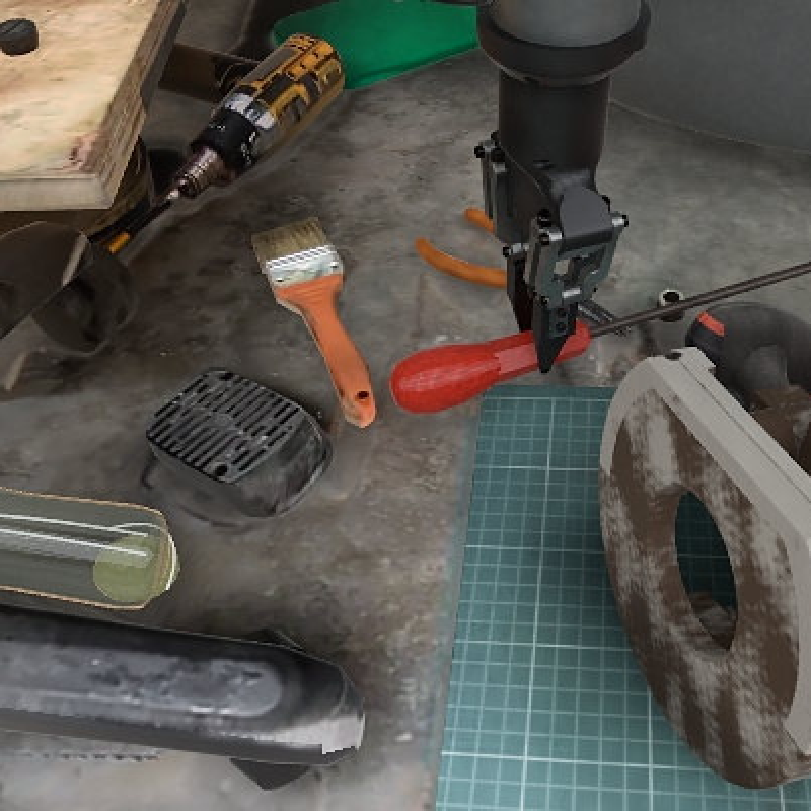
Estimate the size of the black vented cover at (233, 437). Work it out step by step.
Actual span: about 9.2 cm
Endpoints: (170, 400), (312, 484)
Span in the image = sqrt((312 - 170)^2 + (484 - 400)^2) = 165 px
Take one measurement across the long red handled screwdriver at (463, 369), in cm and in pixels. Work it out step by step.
Actual span: about 3.1 cm
Endpoints: (456, 343), (471, 399)
Span in the image = sqrt((471 - 456)^2 + (399 - 343)^2) = 58 px
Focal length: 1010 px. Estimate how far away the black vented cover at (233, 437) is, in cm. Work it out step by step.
Depth = focal length * actual span / span in the image = 1010 * 9.2 / 165 = 56.3 cm
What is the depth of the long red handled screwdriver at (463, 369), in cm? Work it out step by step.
Depth = focal length * actual span / span in the image = 1010 * 3.1 / 58 = 54.0 cm
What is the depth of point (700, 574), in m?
0.506
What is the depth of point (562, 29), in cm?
39.1
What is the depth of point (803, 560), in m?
0.329
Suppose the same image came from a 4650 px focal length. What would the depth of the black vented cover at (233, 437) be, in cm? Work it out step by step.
Depth = focal length * actual span / span in the image = 4650 * 9.2 / 165 = 259.3 cm
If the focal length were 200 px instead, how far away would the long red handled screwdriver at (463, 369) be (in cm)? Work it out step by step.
Depth = focal length * actual span / span in the image = 200 * 3.1 / 58 = 10.7 cm
